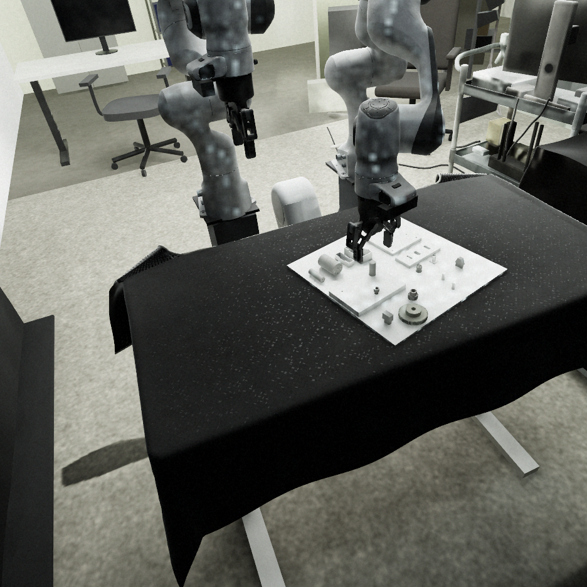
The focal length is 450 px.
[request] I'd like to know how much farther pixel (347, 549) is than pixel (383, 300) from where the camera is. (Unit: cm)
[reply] 34
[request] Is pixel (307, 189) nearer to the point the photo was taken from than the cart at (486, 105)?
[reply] Yep.
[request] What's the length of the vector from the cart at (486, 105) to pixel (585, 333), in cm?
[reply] 165
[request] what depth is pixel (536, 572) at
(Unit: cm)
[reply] 126
